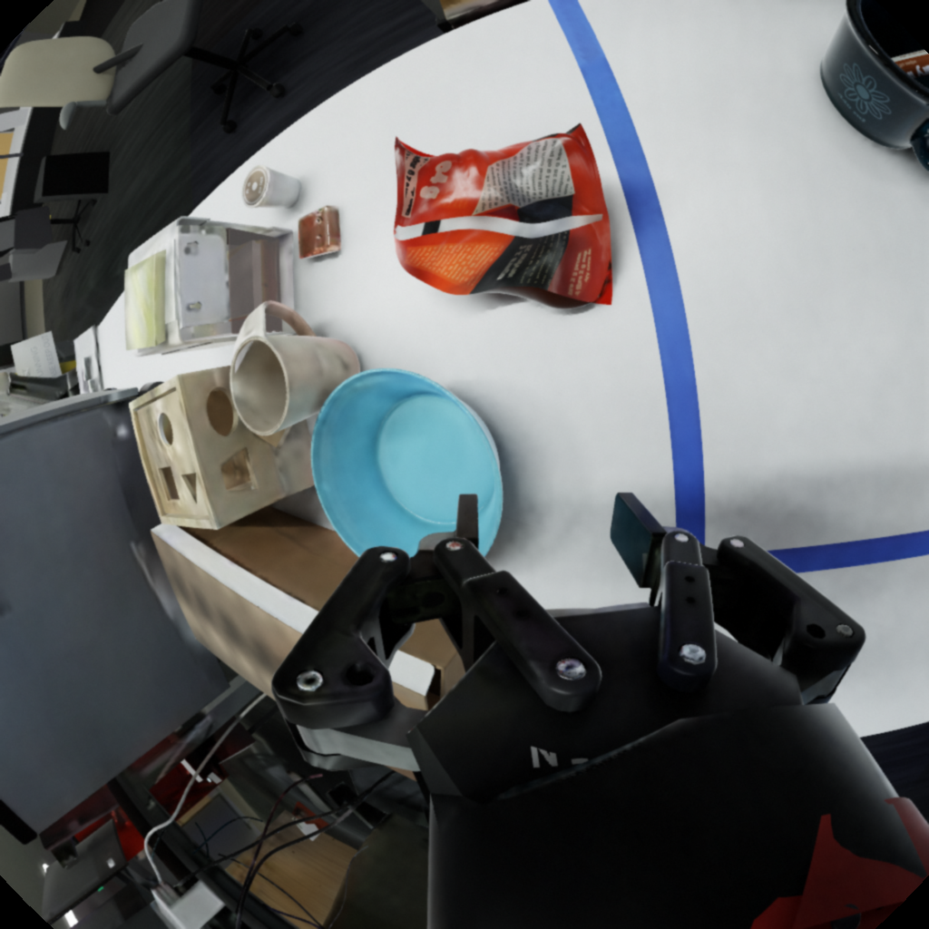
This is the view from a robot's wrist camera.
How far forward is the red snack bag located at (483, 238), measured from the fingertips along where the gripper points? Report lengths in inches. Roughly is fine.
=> 5 in
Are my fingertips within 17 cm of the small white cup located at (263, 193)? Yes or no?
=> no
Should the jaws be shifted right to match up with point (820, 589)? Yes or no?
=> yes
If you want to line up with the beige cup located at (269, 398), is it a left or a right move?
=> left
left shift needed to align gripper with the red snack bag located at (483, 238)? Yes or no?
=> yes
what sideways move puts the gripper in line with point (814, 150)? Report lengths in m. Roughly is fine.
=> 0.22 m right
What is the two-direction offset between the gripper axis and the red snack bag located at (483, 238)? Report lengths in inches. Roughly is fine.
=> 1 in left and 5 in up
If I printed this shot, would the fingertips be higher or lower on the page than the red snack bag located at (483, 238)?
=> lower
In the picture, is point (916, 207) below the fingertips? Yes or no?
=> no
